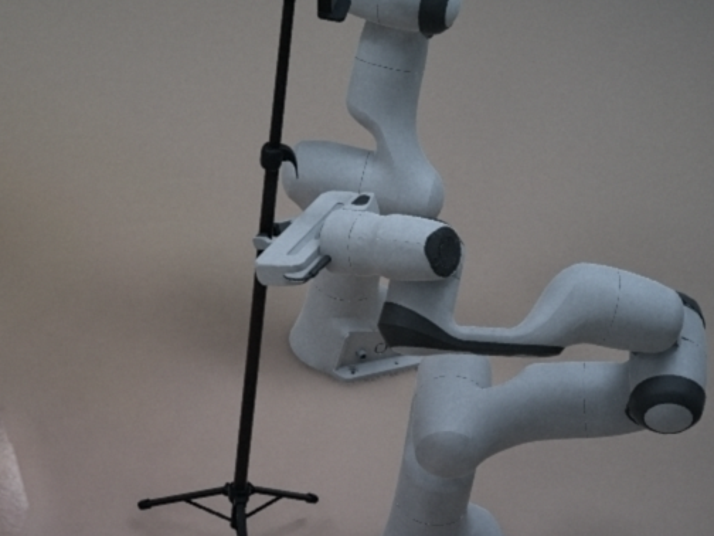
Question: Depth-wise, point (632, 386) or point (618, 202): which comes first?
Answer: Point (632, 386)

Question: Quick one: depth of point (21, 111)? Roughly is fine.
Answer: 5.6 metres

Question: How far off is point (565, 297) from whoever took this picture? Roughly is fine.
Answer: 4.4 metres

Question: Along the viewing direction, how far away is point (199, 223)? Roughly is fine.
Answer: 5.5 metres

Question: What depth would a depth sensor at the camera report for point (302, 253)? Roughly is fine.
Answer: 4.4 metres

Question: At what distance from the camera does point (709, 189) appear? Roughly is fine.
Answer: 5.7 metres

